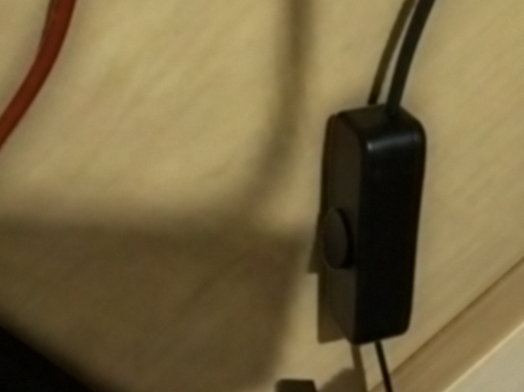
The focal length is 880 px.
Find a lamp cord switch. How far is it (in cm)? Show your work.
Location: (367, 295)
Endpoints: (362, 345), (382, 103)
Size in the image = √((382 − 362)² + (345 − 103)²) = 243 px
True size ≈ 5.8 cm
Distance = focal length × true size ÷ size in the image = 880 × 5.8 ÷ 243 = 21.0 cm
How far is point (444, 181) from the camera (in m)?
0.223
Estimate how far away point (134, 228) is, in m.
0.197
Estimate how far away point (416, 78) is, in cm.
20.4
